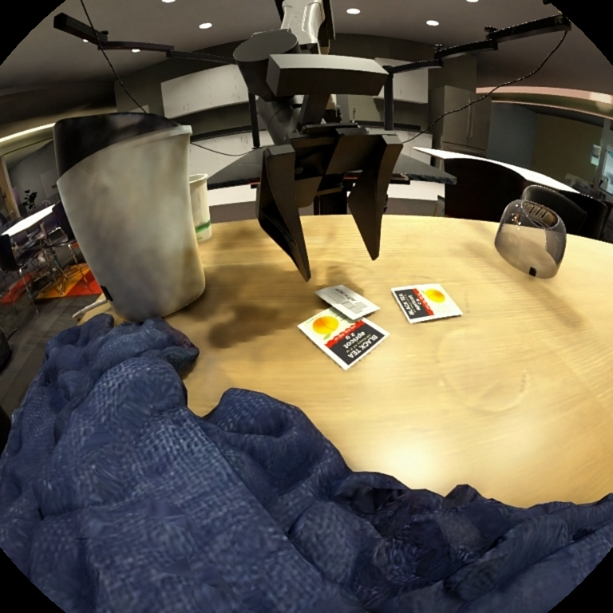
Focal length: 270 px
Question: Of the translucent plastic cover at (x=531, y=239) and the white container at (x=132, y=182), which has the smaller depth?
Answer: white container

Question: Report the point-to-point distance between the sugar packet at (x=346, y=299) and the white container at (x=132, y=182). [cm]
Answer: 23.0

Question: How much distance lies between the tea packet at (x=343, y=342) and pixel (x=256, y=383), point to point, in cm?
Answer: 8.1

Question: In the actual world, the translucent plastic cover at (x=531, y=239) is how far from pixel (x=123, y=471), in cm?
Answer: 49.0

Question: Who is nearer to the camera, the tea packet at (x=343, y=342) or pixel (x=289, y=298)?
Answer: tea packet at (x=343, y=342)

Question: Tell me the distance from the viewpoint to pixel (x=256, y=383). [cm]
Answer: 20.1

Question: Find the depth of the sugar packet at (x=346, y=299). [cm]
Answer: 26.8

